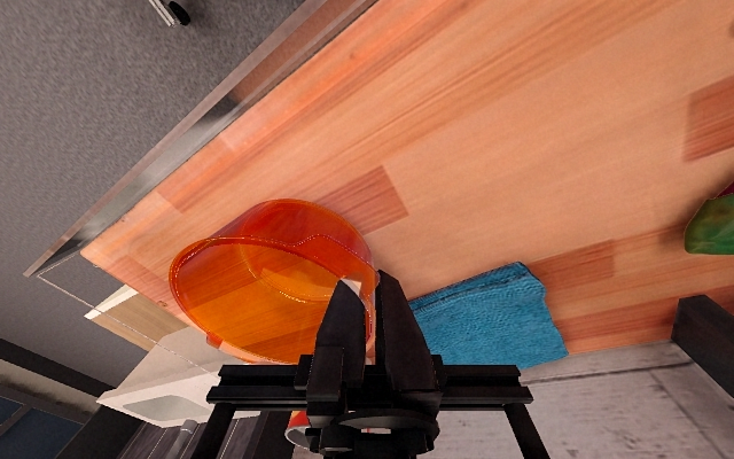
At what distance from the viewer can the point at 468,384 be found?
0.073 m

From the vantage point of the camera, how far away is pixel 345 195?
0.379ft

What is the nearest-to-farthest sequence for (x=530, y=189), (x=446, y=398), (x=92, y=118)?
(x=446, y=398), (x=530, y=189), (x=92, y=118)

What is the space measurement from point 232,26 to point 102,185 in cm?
81.0

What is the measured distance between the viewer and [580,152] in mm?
94

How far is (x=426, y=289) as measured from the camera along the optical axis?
148 mm

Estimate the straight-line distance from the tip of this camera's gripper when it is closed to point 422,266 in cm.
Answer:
4.3

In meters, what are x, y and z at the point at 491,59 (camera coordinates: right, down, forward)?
(0.045, -0.061, 0.080)

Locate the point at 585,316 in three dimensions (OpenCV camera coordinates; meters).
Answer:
(0.145, 0.057, 0.148)

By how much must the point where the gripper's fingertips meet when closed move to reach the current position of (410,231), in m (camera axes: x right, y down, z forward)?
(0.022, -0.027, 0.014)

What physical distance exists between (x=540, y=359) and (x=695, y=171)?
0.142m

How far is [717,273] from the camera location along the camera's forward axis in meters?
0.121

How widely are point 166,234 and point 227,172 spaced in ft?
0.232

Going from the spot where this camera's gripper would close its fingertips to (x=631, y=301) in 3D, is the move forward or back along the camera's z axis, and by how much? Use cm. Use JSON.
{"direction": "forward", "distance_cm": 2.7}

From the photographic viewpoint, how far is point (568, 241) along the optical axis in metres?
0.118

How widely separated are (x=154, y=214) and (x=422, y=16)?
6.69 inches

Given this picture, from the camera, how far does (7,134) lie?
30.40 inches

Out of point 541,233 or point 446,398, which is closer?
point 446,398

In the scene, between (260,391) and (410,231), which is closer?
(260,391)

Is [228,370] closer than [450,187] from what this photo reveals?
Yes

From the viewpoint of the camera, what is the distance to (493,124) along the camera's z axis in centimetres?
9.1

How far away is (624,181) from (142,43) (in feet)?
3.214

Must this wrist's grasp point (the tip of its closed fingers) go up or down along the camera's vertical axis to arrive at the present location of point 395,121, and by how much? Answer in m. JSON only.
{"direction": "up", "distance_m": 0.074}

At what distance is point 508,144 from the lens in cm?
9.5

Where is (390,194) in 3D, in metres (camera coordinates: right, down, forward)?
(0.012, -0.018, 0.113)

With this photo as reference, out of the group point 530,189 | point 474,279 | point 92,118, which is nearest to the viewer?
point 530,189

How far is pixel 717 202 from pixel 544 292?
7.3 cm
